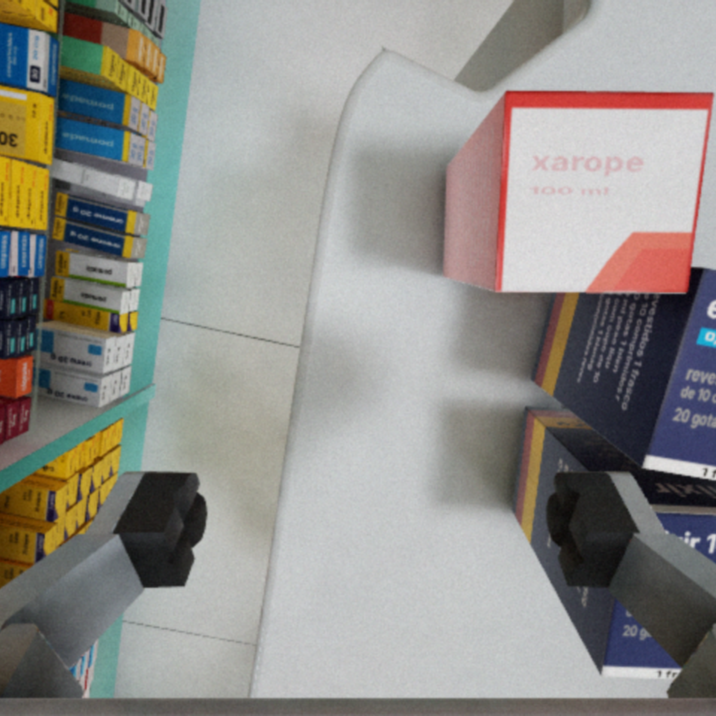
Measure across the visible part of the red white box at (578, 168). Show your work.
Real size ≈ 5.7 cm
Opposite edges: (577, 292), (579, 91)
Apparent size = √((579 - 577)² + (292 - 91)²) = 201 px
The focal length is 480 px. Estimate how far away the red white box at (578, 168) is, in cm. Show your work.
Depth = focal length × real size / apparent size = 480 × 5.7 / 201 = 13.6 cm
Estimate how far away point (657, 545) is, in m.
0.086
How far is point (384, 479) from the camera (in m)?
0.288
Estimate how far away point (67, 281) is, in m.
0.814
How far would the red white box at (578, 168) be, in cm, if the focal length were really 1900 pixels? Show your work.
Depth = focal length × real size / apparent size = 1900 × 5.7 / 201 = 53.9 cm
